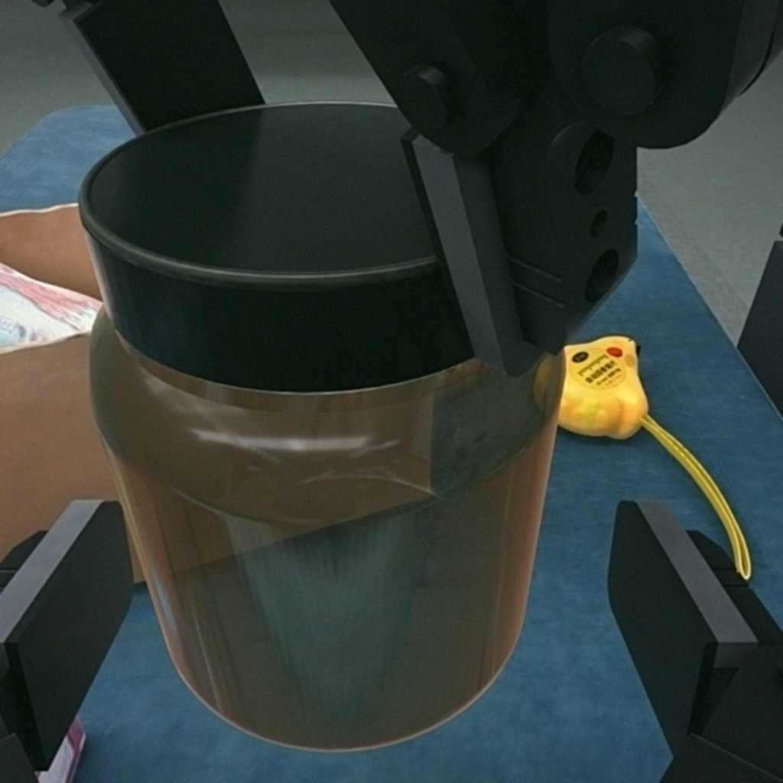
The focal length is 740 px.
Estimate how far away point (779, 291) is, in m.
0.694
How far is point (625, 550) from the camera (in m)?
0.122
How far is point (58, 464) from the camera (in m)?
0.313
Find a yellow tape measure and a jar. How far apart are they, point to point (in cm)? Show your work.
Yellow tape measure: at (612, 384), depth: about 46.6 cm
Jar: at (272, 547), depth: about 9.9 cm
Offset in the image plane: about 15.8 cm
Depth offset = 46.6 - 9.9 = 36.7 cm
Total distance = sqrt(offset in the image plane^2 + depth offset^2) = sqrt(15.8^2 + 36.7^2) = 40.0 cm
